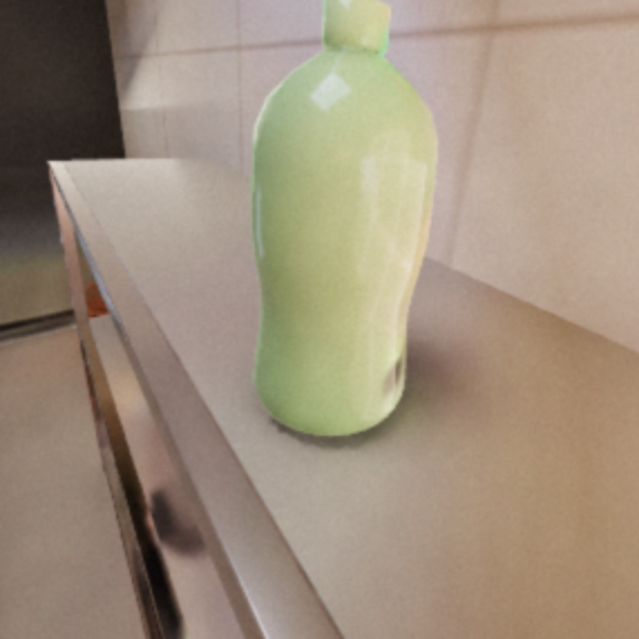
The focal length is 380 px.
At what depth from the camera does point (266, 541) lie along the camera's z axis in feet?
0.65

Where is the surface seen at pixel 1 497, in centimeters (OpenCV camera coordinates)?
(-86.2, 45.4, 129.6)

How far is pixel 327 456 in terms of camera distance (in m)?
0.23

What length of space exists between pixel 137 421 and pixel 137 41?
1.31 m

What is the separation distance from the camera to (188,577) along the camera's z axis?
0.60 meters

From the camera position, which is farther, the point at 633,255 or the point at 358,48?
the point at 633,255

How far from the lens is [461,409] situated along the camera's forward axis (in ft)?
0.85

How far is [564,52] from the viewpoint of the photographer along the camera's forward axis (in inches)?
10.85

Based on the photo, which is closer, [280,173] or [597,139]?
[280,173]

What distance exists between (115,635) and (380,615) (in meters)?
1.11

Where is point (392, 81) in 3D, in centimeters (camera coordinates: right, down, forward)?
(3.3, -10.6, 14.8)

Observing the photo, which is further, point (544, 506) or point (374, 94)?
point (544, 506)

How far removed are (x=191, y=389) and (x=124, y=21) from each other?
5.694ft

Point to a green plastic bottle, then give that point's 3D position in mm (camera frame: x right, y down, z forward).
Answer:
[356, 246], at (18, -35, 167)

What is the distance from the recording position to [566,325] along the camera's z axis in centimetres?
34.9

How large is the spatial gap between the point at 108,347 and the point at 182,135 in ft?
2.11

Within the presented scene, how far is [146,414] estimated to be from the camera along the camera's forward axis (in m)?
0.83

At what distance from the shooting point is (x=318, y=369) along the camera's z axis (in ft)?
0.69
